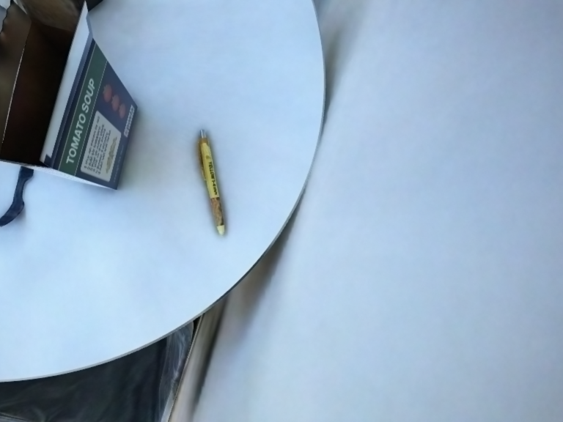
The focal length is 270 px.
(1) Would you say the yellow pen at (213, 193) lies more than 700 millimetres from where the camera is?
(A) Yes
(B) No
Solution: B
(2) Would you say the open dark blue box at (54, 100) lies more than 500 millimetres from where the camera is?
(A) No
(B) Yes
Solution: A
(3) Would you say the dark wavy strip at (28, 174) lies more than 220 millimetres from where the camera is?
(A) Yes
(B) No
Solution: A
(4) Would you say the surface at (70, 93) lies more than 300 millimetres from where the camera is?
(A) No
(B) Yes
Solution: A
